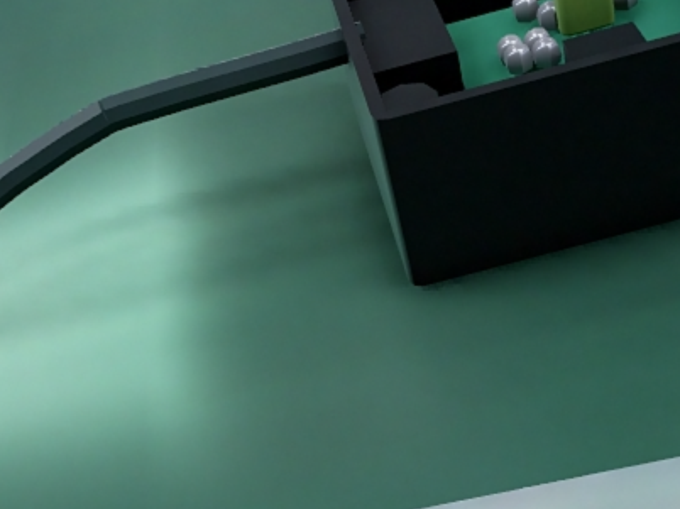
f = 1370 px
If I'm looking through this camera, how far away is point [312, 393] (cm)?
17.5
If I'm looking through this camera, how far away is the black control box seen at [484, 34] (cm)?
20.6
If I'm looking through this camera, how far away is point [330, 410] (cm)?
17.2
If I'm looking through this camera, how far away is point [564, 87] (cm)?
17.1
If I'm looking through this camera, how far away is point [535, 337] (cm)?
17.5
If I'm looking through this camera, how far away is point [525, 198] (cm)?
18.0
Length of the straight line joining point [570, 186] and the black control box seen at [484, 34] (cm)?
3.6
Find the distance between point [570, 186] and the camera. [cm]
18.0
